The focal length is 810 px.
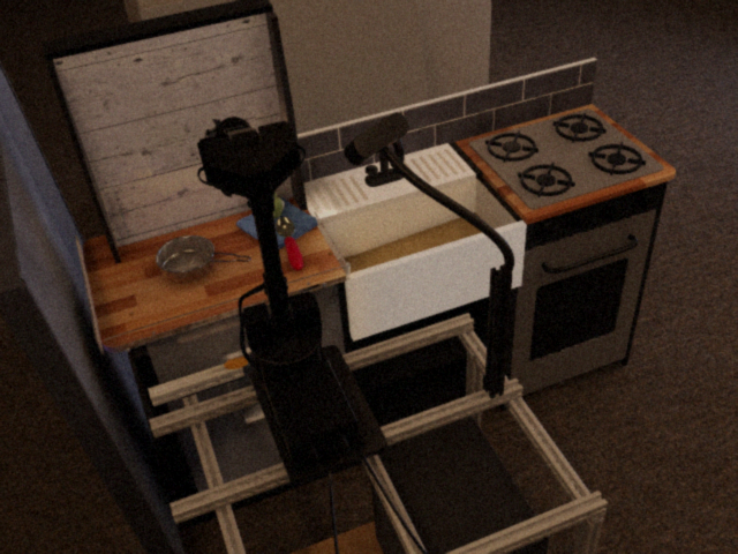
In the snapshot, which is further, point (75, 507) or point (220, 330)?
point (75, 507)

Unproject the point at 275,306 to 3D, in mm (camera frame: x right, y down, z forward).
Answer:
(-117, 37, 1007)

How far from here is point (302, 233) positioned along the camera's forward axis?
1395 millimetres

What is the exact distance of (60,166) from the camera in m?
2.601

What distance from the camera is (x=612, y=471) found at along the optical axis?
1617 millimetres

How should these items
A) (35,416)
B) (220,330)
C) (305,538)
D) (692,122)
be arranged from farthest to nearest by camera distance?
1. (692,122)
2. (35,416)
3. (305,538)
4. (220,330)

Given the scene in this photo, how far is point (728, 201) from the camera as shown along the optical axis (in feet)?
7.387

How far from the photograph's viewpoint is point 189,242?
1.372 metres

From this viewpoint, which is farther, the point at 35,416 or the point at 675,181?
the point at 675,181

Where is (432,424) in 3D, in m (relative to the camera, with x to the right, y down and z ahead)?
(0.086, 0.198, 1.089)

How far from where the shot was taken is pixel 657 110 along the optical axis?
2.636 metres

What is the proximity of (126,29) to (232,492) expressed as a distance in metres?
0.697

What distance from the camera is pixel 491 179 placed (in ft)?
4.875

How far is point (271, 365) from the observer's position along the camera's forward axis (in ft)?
3.421

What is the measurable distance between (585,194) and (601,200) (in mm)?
30

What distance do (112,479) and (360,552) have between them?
1.367 feet

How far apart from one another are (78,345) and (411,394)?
0.773m
